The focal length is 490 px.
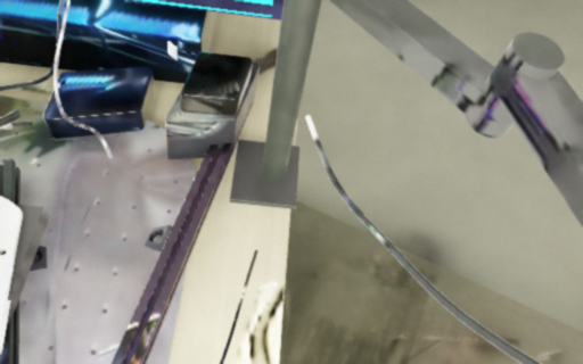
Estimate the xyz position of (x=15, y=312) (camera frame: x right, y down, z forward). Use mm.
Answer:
(-267, 126, 471)

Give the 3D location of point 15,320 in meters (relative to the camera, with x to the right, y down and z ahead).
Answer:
(-0.265, 0.133, 0.467)

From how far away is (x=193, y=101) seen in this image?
1.741 ft

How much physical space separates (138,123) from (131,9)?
0.148 metres

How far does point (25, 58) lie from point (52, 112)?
14.1cm

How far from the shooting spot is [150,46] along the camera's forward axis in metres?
0.620

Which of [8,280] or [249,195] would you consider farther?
[249,195]

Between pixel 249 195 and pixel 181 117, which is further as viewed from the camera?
pixel 249 195

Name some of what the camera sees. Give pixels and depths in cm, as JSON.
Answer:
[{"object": "grey rectangular box", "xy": [180, 125], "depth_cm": 54.4}]

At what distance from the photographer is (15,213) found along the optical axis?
48.6 cm

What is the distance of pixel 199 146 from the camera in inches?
22.90

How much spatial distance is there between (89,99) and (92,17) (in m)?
0.107

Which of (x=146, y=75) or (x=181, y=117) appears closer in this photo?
(x=181, y=117)

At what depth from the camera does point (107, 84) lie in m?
0.596

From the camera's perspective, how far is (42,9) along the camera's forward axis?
23.55 inches

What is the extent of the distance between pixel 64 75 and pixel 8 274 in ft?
0.853

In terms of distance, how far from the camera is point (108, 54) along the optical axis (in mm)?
635

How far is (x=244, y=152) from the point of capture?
61.5 cm
